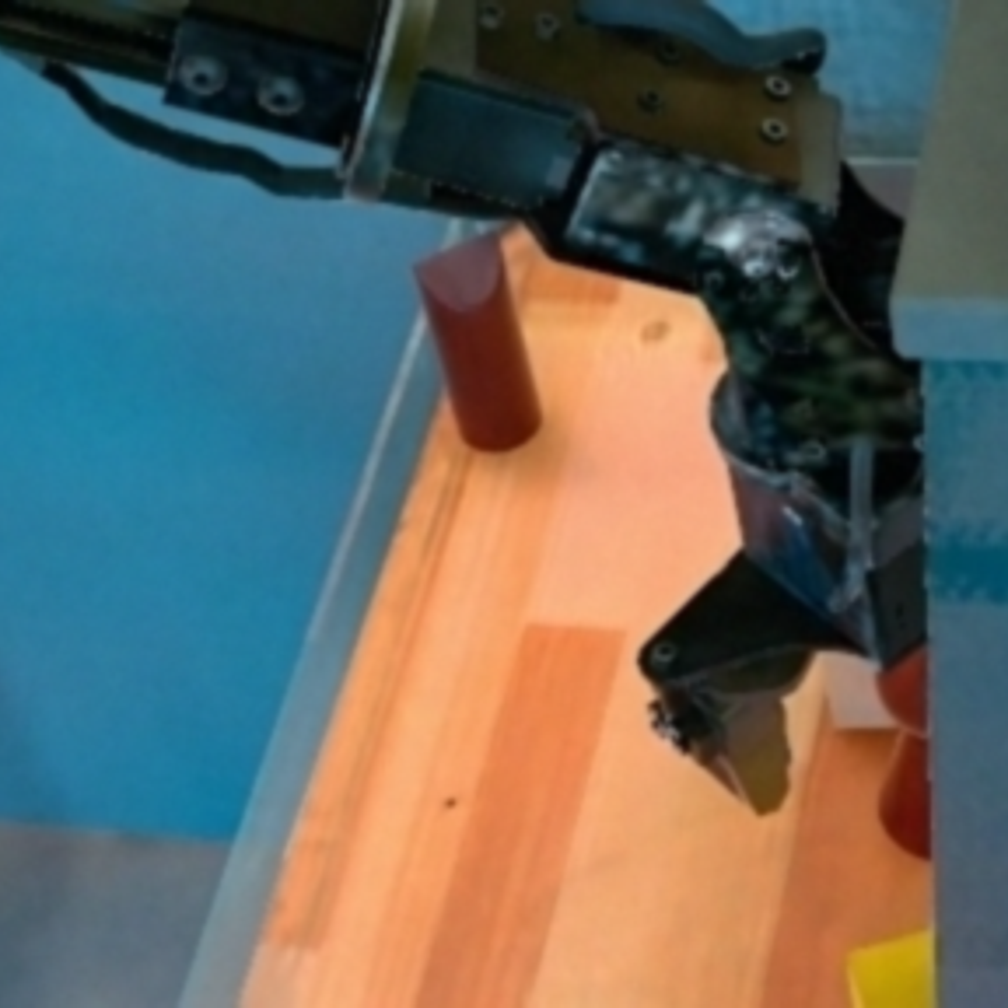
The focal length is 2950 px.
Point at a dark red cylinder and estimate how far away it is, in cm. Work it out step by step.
Pixel: (481, 334)
Edges: (437, 356), (524, 334)
Span in pixels = √((524 - 437)² + (356 - 334)²) = 90 px
Actual span ≈ 2.7 cm
Distance = focal length · actual span / span in pixels = 2950 · 2.7 / 90 = 88.5 cm
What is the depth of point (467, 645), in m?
0.86
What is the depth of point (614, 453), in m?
0.90
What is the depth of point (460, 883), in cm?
80.1
